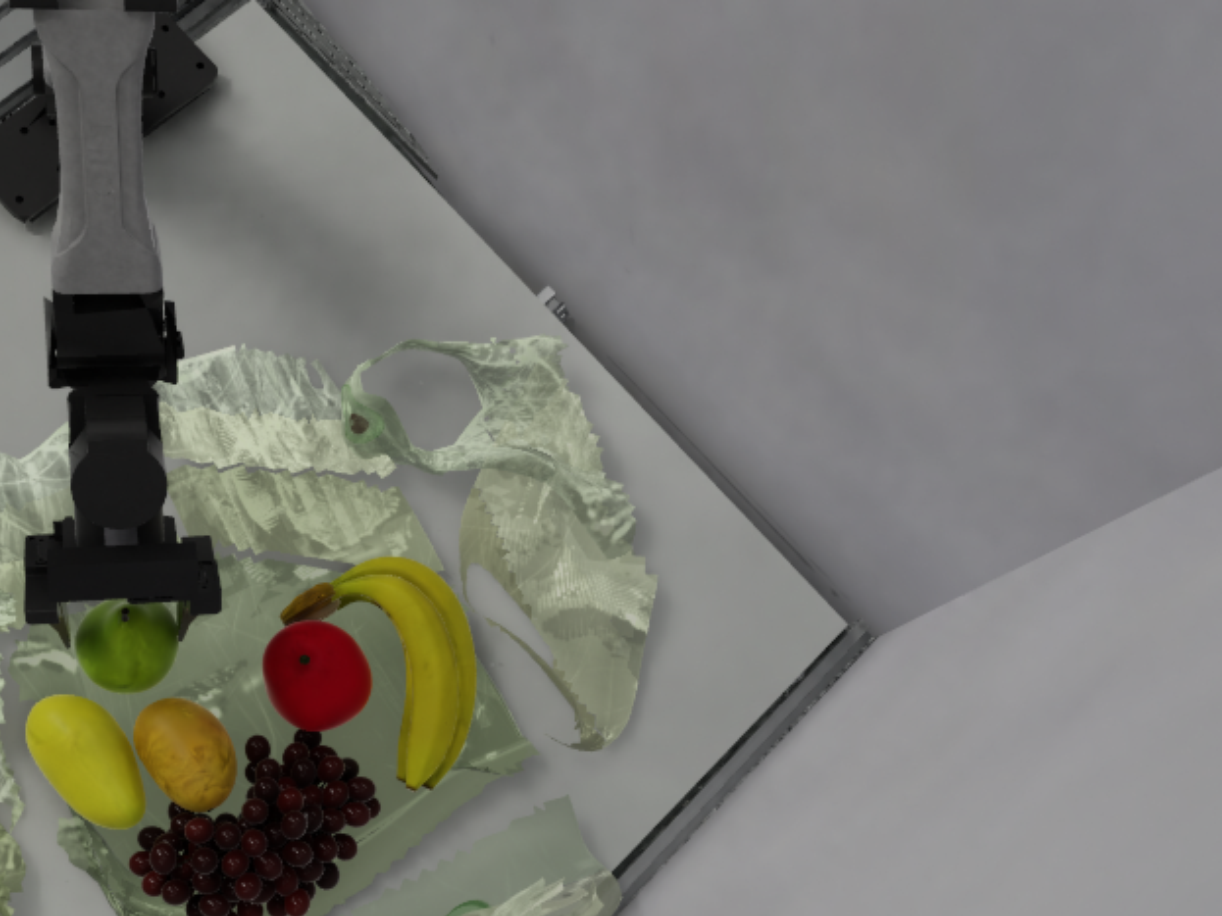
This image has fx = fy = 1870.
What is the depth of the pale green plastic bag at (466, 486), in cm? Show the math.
True size ≈ 38.0 cm
Edges: (220, 349), (654, 592)
Size in pixels = √((654 - 220)² + (592 - 349)²) = 497 px
Distance from the camera = focal length × true size / size in pixels = 1870 × 38.0 / 497 = 143.0 cm
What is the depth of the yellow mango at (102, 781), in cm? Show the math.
True size ≈ 10.8 cm
Edges: (47, 698), (133, 827)
Size in pixels = √((133 - 47)² + (827 - 698)²) = 155 px
Distance from the camera = focal length × true size / size in pixels = 1870 × 10.8 / 155 = 130.3 cm
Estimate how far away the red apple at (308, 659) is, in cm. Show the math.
True size ≈ 8.2 cm
Edges: (290, 624), (341, 725)
Size in pixels = √((341 - 290)² + (725 - 624)²) = 113 px
Distance from the camera = focal length × true size / size in pixels = 1870 × 8.2 / 113 = 135.7 cm
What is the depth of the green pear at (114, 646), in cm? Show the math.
True size ≈ 7.1 cm
Edges: (75, 646), (178, 646)
Size in pixels = 178 - 75 = 103 px
Distance from the camera = focal length × true size / size in pixels = 1870 × 7.1 / 103 = 128.9 cm
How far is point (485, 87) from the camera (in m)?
1.40
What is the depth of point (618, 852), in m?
1.43
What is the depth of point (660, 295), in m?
1.42
